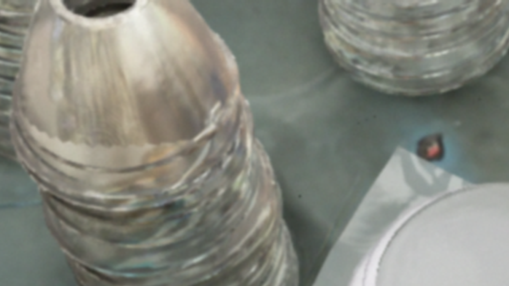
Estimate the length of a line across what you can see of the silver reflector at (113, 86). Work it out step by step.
Real span ≈ 7.5 cm
Endpoints: (12, 86), (238, 86)
Span in pixels = 238 - 12 = 226 px
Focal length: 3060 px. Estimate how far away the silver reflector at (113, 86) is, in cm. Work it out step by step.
Distance = focal length × real span / span in pixels = 3060 × 7.5 / 226 = 101.5 cm
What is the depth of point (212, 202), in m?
1.035
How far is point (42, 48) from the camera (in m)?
0.990
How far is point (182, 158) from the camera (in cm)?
100.1
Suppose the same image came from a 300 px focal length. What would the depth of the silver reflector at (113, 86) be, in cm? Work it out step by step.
Distance = focal length × real span / span in pixels = 300 × 7.5 / 226 = 10.0 cm
